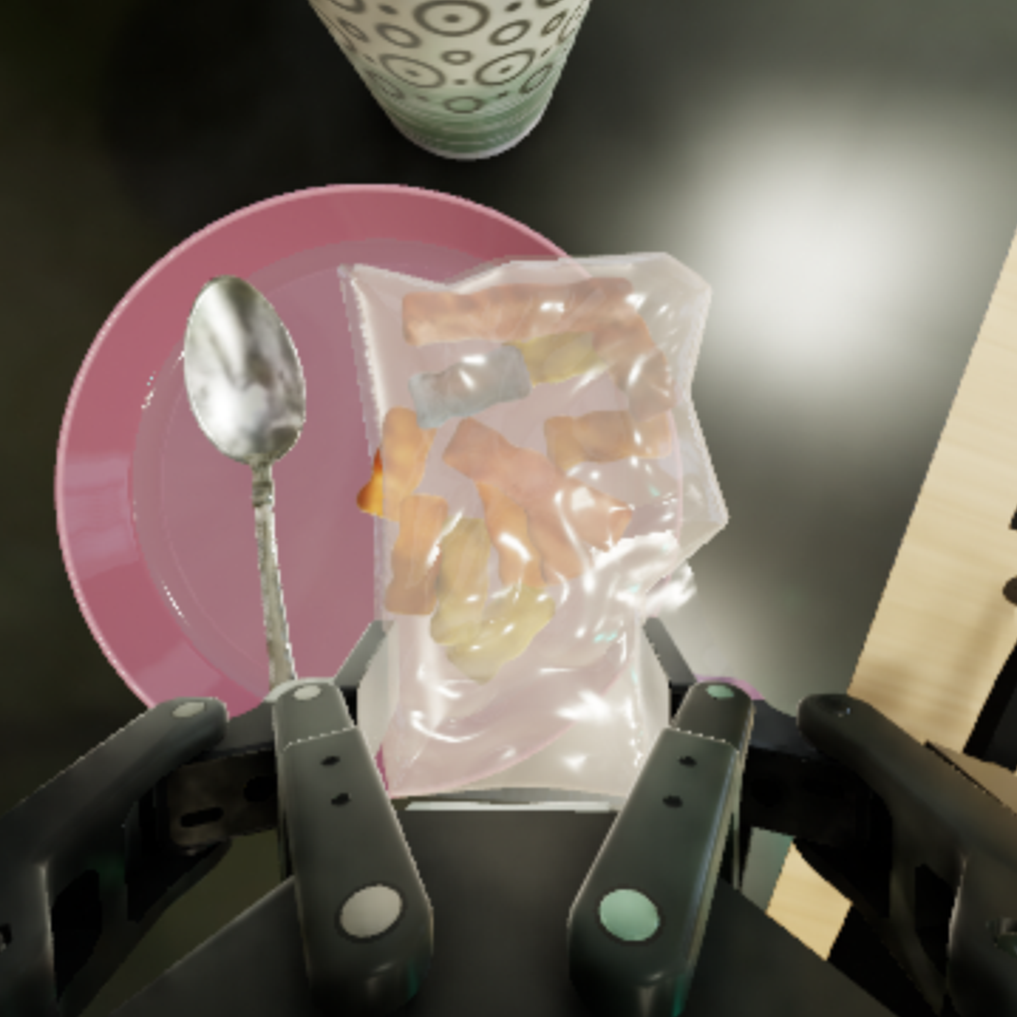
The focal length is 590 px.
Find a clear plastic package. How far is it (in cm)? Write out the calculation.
Pixel: (497, 437)
Edge pixels: (374, 542), (727, 515)
Span in pixels = √((727 - 374)² + (542 - 515)²) = 354 px
Actual span ≈ 8.7 cm
Distance = focal length · actual span / span in pixels = 590 · 8.7 / 354 = 14.5 cm
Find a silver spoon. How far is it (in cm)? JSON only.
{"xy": [230, 332], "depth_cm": 18.4}
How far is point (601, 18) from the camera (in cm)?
19.2
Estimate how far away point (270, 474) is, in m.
0.186
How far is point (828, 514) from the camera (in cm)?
20.7
